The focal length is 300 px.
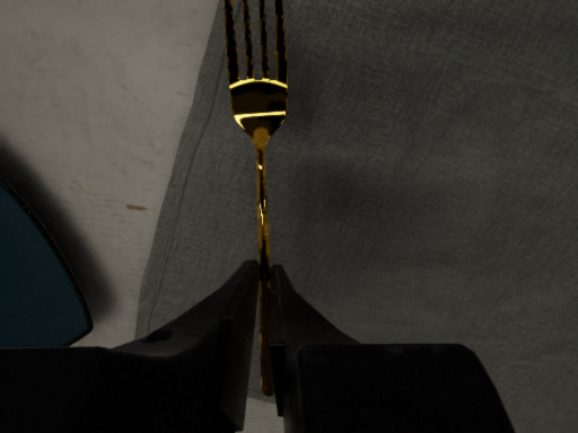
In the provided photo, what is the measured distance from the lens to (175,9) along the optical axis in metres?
0.15

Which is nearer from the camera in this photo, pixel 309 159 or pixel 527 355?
pixel 309 159

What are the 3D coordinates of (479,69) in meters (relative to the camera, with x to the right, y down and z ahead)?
(0.103, -0.080, 0.161)

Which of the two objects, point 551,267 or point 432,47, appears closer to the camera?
point 432,47

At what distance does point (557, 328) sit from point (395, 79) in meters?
0.23

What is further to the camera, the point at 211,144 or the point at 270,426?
the point at 270,426

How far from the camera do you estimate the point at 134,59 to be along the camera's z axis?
0.16 m

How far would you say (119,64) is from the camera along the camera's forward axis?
0.530 ft

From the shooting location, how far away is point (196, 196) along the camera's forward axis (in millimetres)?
189

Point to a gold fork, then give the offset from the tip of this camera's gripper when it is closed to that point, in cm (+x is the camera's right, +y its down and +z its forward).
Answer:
[264, 96], offset (0.2, -6.9, -1.9)

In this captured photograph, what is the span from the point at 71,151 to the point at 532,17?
26.4 centimetres

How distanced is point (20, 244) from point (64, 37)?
130 mm

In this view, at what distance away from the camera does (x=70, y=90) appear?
167 mm

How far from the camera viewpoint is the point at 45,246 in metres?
0.18

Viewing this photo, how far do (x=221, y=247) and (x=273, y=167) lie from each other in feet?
0.22

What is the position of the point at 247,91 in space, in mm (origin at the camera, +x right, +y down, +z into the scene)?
(-17, -50, 120)

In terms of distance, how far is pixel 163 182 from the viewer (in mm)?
187

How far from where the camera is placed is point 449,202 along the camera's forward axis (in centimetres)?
19.0
